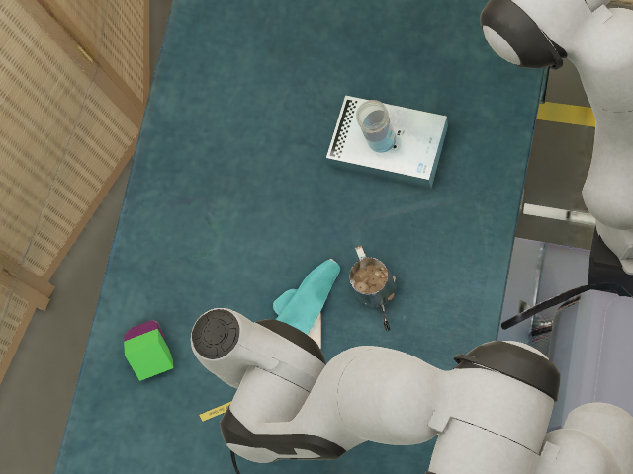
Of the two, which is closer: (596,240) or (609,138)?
(609,138)

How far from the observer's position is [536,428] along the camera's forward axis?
4.614 feet

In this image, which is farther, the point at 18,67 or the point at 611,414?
the point at 18,67

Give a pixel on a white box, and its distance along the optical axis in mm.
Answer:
(421, 134), 2219 mm

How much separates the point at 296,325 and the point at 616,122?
73.3 centimetres

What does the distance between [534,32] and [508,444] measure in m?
0.506

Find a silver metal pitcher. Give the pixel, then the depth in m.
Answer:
(379, 297), 2.145 m

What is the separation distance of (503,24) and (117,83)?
5.196 feet

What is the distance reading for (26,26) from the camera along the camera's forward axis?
2582 millimetres

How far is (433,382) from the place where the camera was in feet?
4.698

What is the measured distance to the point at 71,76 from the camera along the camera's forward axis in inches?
110.38

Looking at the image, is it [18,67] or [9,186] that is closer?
[18,67]

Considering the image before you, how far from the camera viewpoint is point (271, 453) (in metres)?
1.668

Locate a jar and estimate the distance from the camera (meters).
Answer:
(379,144), 2.184 meters

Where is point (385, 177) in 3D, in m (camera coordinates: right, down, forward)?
(0.119, -0.104, 2.249)

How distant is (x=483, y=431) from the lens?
1.392m

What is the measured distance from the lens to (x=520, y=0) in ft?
5.144

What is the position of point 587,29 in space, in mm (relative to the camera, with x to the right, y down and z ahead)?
(331, -255, 1585)

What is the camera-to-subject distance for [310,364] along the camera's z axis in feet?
5.637

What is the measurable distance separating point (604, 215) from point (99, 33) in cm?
150.1
